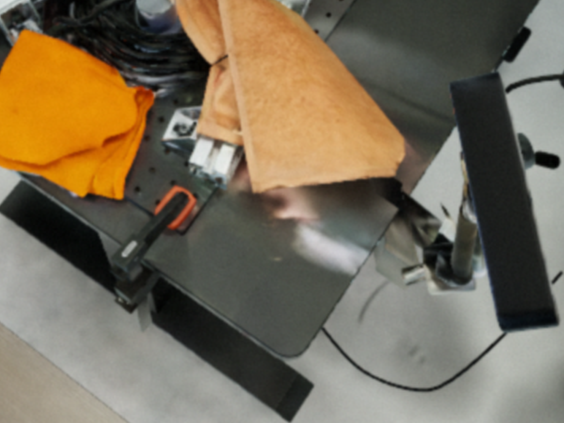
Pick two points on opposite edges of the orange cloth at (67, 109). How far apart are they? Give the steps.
Physical span ≈ 13.8 cm
Edges: (43, 177), (88, 53)
Span in pixels = √((88 - 43)² + (177 - 53)²) = 132 px
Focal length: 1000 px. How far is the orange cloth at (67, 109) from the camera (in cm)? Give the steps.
Distance = focal length × physical span / span in pixels = 1000 × 13.8 / 132 = 104.5 cm
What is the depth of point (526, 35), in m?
1.730
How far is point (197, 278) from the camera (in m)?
0.961
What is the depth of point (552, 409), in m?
1.518
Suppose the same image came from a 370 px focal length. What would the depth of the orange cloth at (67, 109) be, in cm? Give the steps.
Distance = focal length × physical span / span in pixels = 370 × 13.8 / 132 = 38.7 cm
